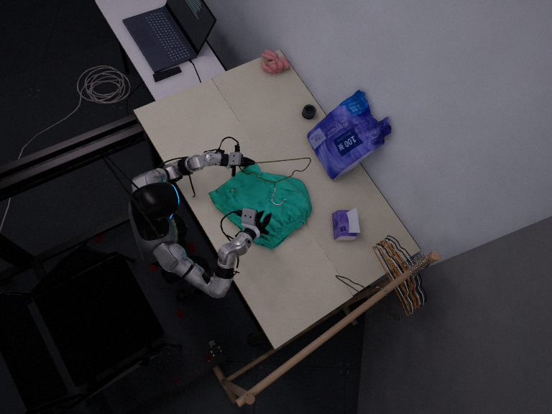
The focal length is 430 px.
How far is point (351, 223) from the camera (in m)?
1.85
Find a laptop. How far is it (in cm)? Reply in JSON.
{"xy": [184, 35], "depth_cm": 230.1}
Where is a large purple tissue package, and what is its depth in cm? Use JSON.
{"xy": [334, 141], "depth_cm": 188.2}
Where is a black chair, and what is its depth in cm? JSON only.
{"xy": [95, 324], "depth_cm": 190.5}
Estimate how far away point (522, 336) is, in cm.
129.9
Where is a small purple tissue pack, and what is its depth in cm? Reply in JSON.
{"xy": [343, 225], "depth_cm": 185.4}
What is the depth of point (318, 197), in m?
1.95
